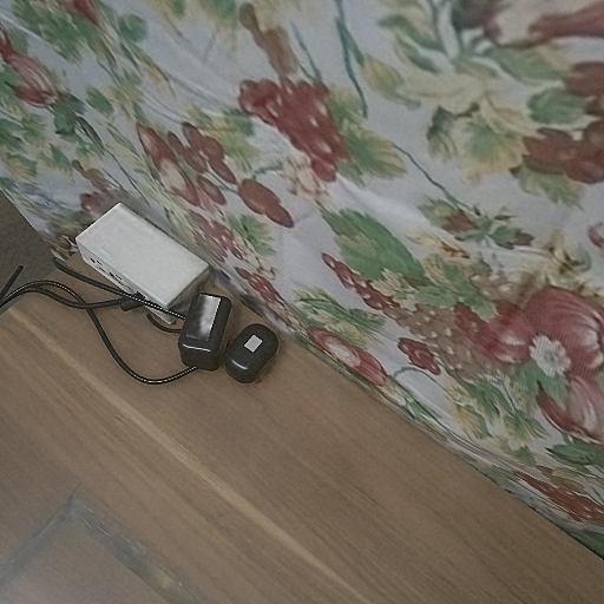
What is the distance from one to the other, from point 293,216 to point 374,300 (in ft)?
0.322

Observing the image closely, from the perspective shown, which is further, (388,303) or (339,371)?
(339,371)

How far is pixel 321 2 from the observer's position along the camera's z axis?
32.4 centimetres

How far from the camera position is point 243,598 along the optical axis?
0.573 meters

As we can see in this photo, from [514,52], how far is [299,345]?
1.528 feet

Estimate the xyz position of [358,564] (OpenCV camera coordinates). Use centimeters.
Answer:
(5.3, 24.9, 59.3)

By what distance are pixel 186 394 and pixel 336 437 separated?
0.541 ft

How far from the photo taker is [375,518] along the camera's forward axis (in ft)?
2.016

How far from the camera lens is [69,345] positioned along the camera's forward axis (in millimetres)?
687

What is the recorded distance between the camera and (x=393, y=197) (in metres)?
0.408

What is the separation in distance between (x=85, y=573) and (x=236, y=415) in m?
0.202

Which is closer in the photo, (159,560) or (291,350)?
(159,560)

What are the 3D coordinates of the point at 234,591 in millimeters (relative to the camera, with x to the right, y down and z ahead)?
(-62, 266, 575)

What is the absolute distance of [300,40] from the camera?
0.356 metres

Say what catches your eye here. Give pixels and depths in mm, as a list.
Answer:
- black power adapter (199, 354): 642 mm
- white box (118, 251): 694 mm

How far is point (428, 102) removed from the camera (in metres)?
0.325

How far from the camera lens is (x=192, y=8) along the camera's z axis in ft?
1.292

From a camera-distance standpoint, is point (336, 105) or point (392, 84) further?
point (336, 105)
